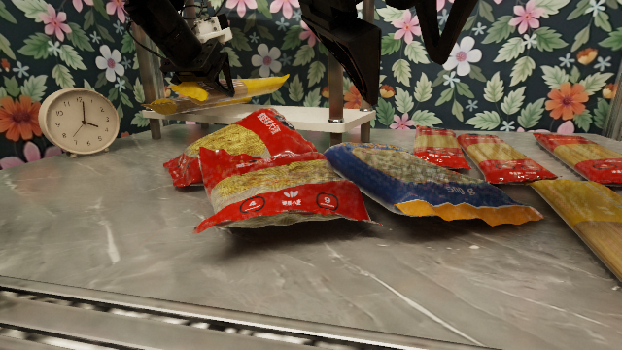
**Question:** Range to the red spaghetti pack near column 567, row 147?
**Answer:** The camera is separated from the red spaghetti pack near column 567, row 147 by 0.549 meters.

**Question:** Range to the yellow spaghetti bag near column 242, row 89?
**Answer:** The camera is separated from the yellow spaghetti bag near column 242, row 89 by 0.648 meters.

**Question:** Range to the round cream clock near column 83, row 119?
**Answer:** The camera is separated from the round cream clock near column 83, row 119 by 0.619 meters.

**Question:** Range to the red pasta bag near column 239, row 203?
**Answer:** The camera is separated from the red pasta bag near column 239, row 203 by 0.287 meters.

